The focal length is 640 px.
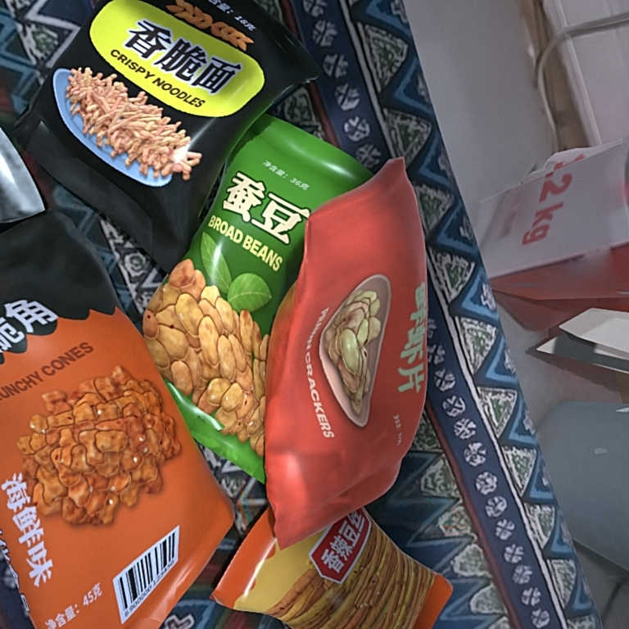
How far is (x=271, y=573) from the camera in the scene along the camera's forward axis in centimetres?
28.5

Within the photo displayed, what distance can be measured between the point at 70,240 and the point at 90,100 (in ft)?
0.176

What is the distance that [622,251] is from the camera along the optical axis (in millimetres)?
619

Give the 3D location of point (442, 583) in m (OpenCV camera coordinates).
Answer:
(0.065, 0.136, 0.321)

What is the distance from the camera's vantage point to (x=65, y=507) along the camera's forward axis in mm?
227

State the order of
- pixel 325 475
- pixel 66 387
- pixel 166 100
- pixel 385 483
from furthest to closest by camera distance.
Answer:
1. pixel 385 483
2. pixel 325 475
3. pixel 166 100
4. pixel 66 387

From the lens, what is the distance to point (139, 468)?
0.233 metres

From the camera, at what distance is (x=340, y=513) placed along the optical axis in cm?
27.7

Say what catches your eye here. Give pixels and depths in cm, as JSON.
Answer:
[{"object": "black snack bag", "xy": [124, 127], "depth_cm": 22.8}, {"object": "red snack bag", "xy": [355, 396], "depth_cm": 26.9}]

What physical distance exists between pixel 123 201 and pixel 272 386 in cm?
9.4

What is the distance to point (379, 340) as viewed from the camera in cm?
26.7

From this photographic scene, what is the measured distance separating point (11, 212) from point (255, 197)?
0.091 metres

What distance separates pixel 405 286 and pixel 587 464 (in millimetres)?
686

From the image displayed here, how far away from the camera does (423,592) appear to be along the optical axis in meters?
0.308

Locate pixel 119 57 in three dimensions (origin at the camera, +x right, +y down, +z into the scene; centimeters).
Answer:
(-7.3, -9.6, 23.8)

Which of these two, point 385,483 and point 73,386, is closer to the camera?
point 73,386

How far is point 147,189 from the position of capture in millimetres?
233

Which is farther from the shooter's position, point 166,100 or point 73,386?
point 166,100
